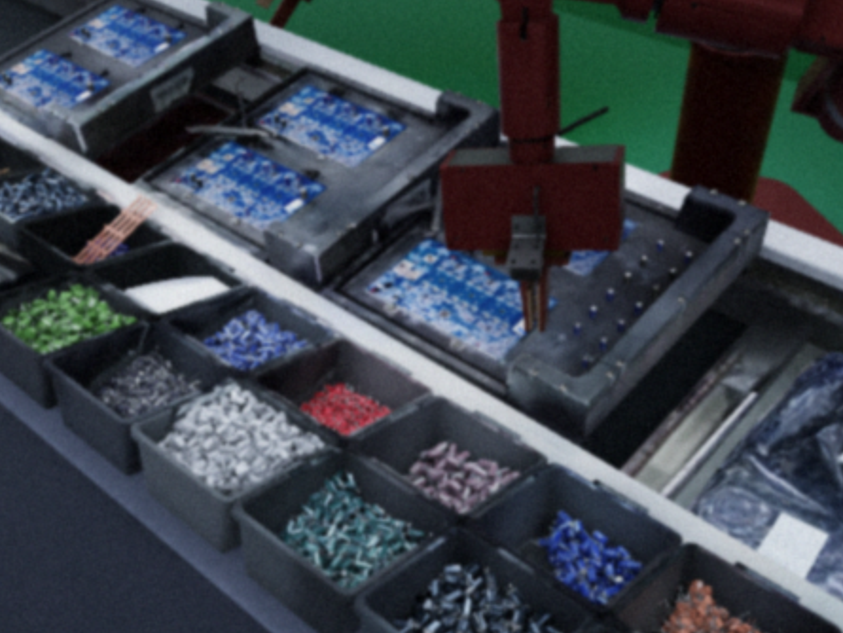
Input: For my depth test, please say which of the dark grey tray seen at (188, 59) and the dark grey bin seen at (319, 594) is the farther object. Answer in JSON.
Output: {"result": "dark grey tray"}
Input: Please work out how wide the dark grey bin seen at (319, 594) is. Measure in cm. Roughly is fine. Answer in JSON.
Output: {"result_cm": 13}
